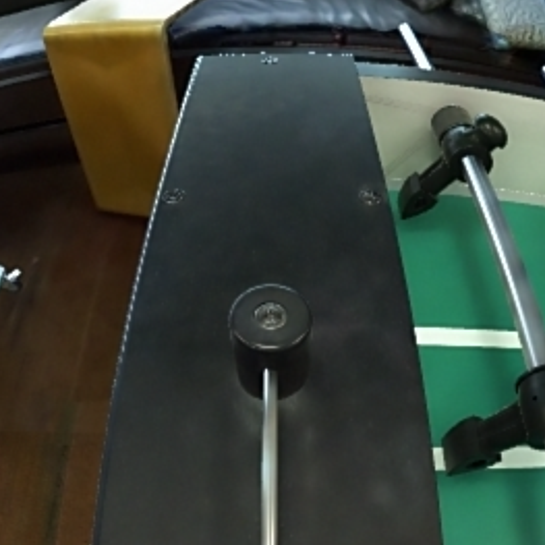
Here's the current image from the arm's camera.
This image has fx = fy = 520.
Find the distance between the side table at column 127, row 17 and the camera. Say it as you would aloud.
Answer:
One hundred twelve centimetres
Find the distance between the spot at pixel column 106, row 272 and the camera. Say it as you would aloud.
Answer:
One hundred forty-two centimetres
Find the distance between the spot at pixel column 479, row 106 and the camera. Say it as you would aloud.
Answer:
Thirty-eight centimetres
Find the distance between the spot at pixel column 9, row 81 and the camera. Say it as you would aloud.
Answer:
One hundred fifty-three centimetres
Find the distance between the spot at pixel column 398, row 326 and the camera. Say it as you would aloud.
Answer:
Twenty centimetres
Find the distance between the spot at pixel column 527, row 228 and the camera. Say it as you would aloud.
Answer:
Forty-two centimetres
